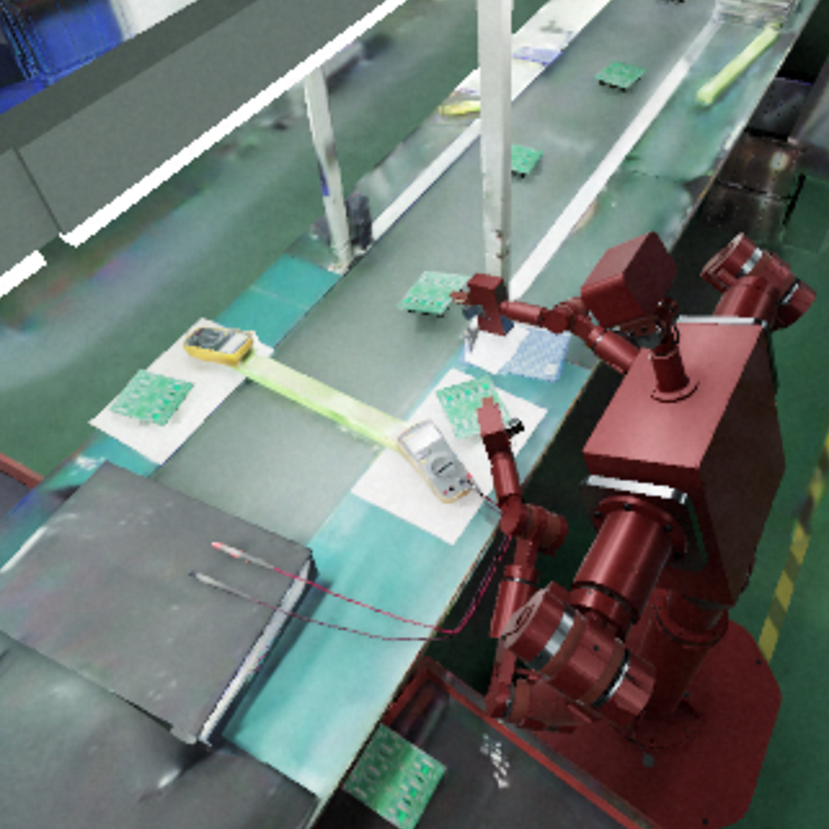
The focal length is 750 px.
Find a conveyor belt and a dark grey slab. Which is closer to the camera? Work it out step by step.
Conveyor belt: at (597, 112), depth ≈ 246.8 cm
Dark grey slab: at (109, 541), depth ≈ 140.8 cm
Comparison: 140.8 < 246.8
Closer: dark grey slab
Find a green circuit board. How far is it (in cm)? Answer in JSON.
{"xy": [406, 783], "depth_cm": 138.5}
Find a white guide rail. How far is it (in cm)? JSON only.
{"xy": [662, 91], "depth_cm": 251.8}
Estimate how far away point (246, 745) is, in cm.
125.3
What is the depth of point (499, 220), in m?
1.625
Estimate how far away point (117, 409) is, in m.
1.677
